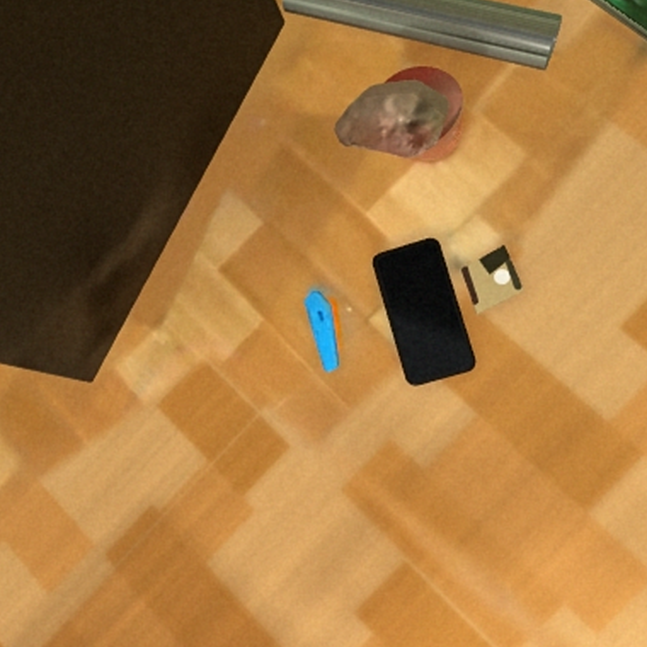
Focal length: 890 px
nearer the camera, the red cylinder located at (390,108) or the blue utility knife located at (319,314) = The red cylinder
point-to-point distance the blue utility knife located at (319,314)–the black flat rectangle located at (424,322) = 116 mm
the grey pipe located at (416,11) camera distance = 974 mm
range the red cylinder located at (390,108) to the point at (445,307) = 240 mm
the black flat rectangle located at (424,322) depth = 966 mm
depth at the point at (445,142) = 894 mm
